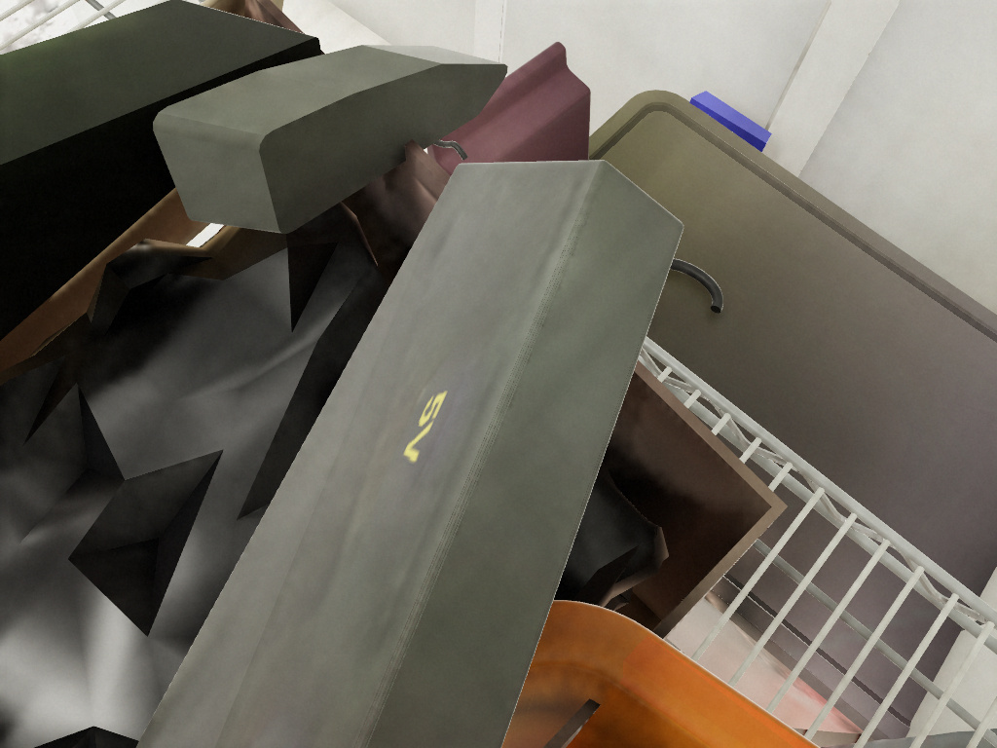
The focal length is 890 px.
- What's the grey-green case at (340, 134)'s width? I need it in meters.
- 0.044 m.
